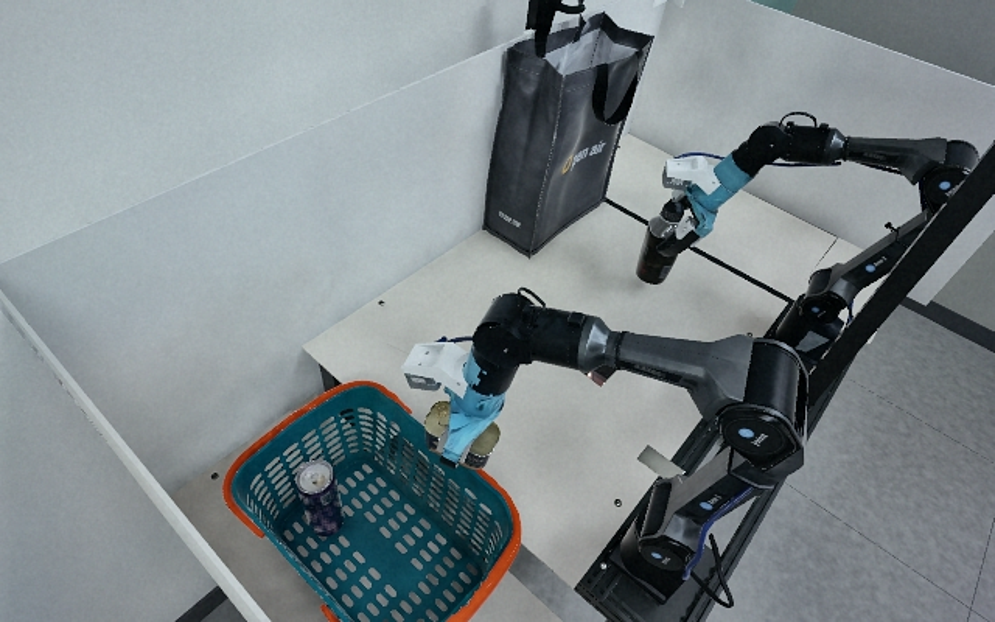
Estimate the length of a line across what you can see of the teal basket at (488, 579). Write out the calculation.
Actual span ≈ 39.4 cm
Edge pixels: (283, 421), (475, 614)
Apparent span = sqrt((475 - 283)^2 + (614 - 421)^2) = 272 px
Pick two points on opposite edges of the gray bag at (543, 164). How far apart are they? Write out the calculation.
Actual span ≈ 47.3 cm
Edge pixels: (518, 251), (588, 18)
Apparent span = sqrt((588 - 518)^2 + (251 - 18)^2) = 243 px
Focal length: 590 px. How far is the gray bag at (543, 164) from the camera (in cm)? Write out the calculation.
Depth = focal length * actual span / apparent span = 590 * 47.3 / 243 = 114.8 cm
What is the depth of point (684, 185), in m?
1.015
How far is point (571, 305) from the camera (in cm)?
117.8
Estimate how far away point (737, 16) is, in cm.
131.3
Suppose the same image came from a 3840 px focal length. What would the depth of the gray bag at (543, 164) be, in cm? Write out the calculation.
Depth = focal length * actual span / apparent span = 3840 * 47.3 / 243 = 747.5 cm
